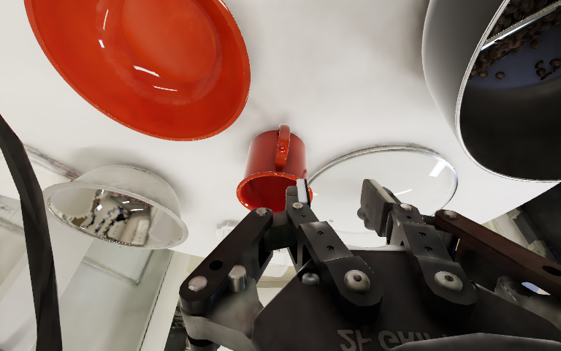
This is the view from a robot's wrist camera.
**Measure the gap from the fingertips to the spoon. Use millimetres.**
roughly 223 millimetres

**Measure the gap from the fingertips to the spot at pixel (258, 131). Use millimetres.**
roughly 177 millimetres

**Measure the gap from the fingertips to the steel bowl near (90, 210). Use millimetres.**
roughly 433 millimetres

**Measure the gap from the fingertips to the spot at pixel (381, 103). Use millimetres.**
roughly 165 millimetres

**Measure the gap from the fingertips to the spot at pixel (329, 62). Use millimetres.**
roughly 147 millimetres

